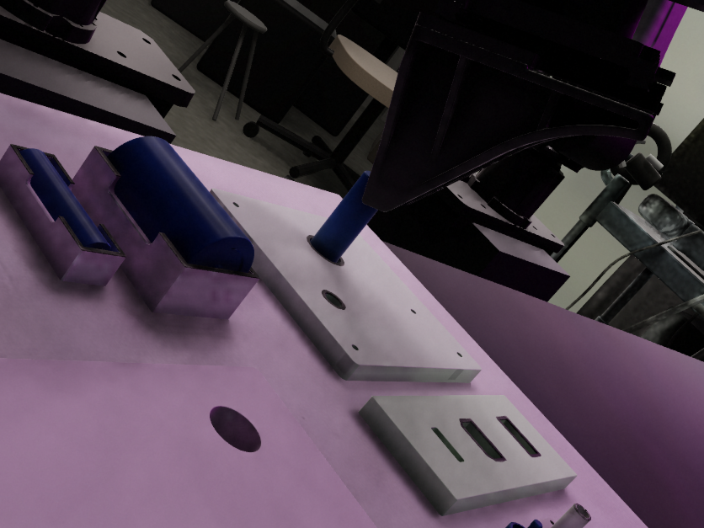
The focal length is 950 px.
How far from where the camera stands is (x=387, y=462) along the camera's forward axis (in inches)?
13.24

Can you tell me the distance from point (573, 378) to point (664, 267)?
1.321 meters

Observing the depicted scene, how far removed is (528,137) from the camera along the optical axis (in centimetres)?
37.8

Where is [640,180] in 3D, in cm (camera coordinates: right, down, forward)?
(57.9, -16.8, 192.4)

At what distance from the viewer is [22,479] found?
0.194 metres

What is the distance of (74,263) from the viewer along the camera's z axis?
0.290 meters

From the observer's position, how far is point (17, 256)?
287 millimetres

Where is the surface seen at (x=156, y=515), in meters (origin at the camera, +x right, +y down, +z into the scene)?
(-0.044, 0.056, 0.212)

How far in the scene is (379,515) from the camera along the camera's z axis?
304mm

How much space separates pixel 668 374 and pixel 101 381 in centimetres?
65.8

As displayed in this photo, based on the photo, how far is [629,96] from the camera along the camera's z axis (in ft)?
1.251

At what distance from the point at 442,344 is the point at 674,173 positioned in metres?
1.696

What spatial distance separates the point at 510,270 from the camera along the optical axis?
816mm

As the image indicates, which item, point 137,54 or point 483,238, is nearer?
point 137,54

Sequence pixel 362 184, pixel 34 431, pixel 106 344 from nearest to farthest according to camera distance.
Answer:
pixel 34 431
pixel 106 344
pixel 362 184

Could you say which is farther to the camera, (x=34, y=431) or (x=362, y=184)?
(x=362, y=184)

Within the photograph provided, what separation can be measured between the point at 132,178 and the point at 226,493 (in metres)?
0.137
